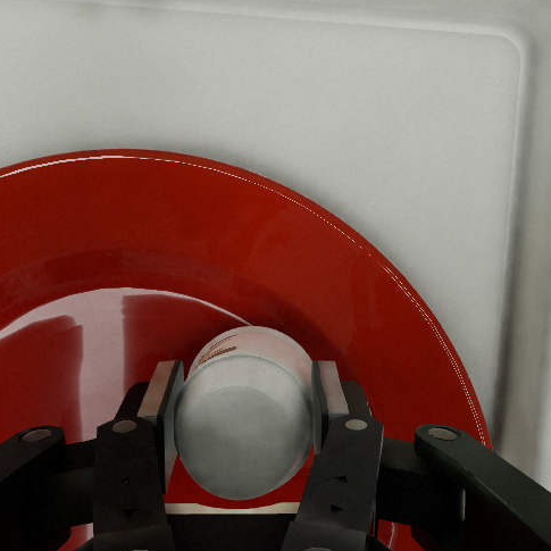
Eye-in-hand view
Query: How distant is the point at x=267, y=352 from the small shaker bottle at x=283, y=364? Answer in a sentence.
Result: I'd say 1.0 cm.
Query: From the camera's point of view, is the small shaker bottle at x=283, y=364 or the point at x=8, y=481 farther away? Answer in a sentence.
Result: That would be the small shaker bottle at x=283, y=364.
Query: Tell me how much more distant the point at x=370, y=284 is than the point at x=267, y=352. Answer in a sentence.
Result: It's 3.8 cm deeper.
